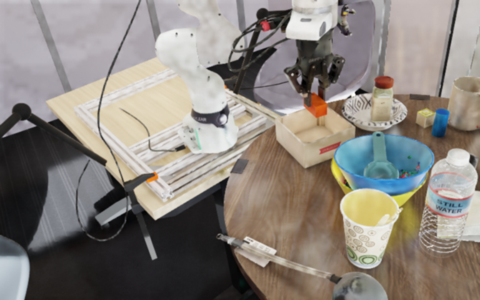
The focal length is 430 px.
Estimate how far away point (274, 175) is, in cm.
93.4
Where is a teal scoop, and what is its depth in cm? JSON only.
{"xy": [375, 167], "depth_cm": 82.7}
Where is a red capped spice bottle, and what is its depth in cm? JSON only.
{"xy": [377, 112], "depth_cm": 103.2}
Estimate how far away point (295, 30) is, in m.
0.794
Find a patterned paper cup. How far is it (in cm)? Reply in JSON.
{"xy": [363, 212], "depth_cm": 72.4}
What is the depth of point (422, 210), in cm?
80.5
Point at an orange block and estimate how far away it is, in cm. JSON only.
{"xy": [319, 110], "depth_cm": 94.4}
